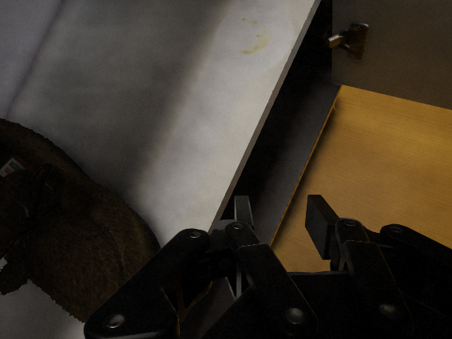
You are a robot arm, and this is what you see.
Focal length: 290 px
claw alignment to the spot at 241,17	left: 1 centimeter, then up: 13 centimeters
EE-frame delta to the spot at 386,74	right: 18 centimeters, then up: 8 centimeters, then forward: 22 centimeters
the brown fuzzy shoe at 40,206 L/R of the fingertips	left
camera range to the brown fuzzy shoe at 40,206	20 centimeters
camera-to-spot at 21,163 distance	27 centimeters
the spot at 21,163 sideways correction	left: 22 centimeters
